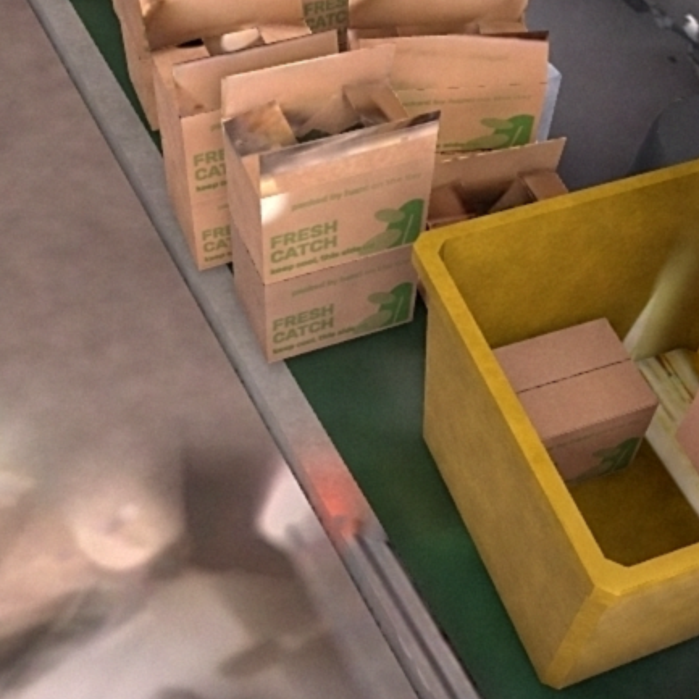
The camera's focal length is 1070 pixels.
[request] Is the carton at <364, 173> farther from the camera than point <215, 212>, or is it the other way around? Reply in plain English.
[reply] I think point <215, 212>.
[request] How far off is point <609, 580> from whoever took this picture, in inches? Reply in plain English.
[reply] Depth: 29.0 in.
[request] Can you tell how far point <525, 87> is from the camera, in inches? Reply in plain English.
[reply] The depth is 45.7 in.
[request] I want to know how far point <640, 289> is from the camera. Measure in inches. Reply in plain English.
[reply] Maybe 43.0 in.
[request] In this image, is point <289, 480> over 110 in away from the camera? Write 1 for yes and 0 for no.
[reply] 0
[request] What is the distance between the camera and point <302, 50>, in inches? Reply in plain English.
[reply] Roughly 43.8 in from the viewpoint.
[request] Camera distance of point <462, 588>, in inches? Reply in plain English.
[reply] 40.9 in or so.
